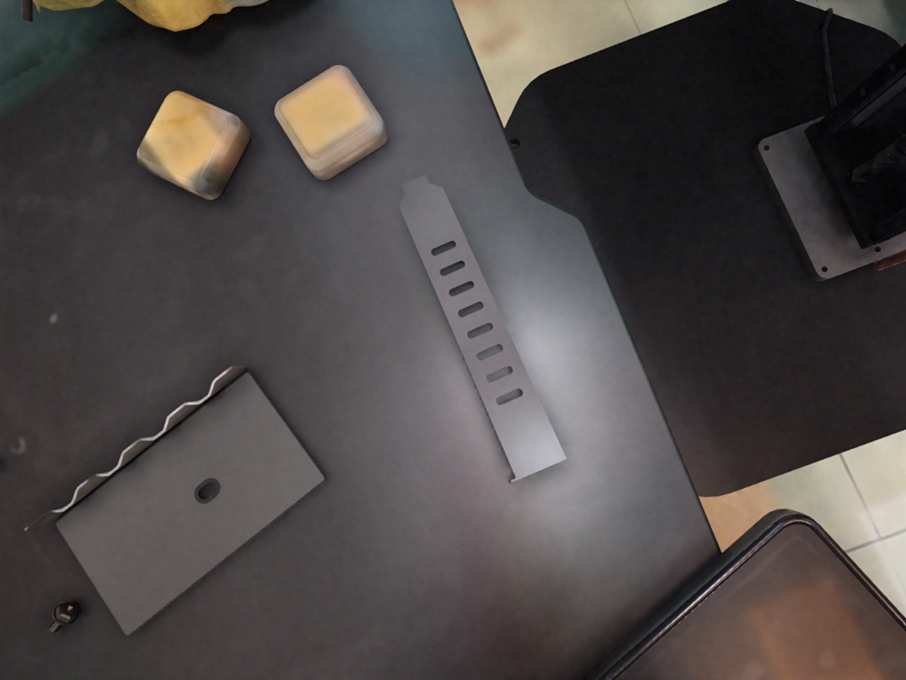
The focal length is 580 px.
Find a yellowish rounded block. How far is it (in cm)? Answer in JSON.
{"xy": [187, 132], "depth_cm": 22.1}
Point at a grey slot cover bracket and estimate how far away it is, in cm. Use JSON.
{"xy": [535, 436], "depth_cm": 20.1}
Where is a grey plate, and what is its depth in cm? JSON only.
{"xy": [151, 555], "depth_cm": 21.4}
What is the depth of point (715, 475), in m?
0.624
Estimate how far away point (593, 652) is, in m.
0.201
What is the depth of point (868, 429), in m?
0.618
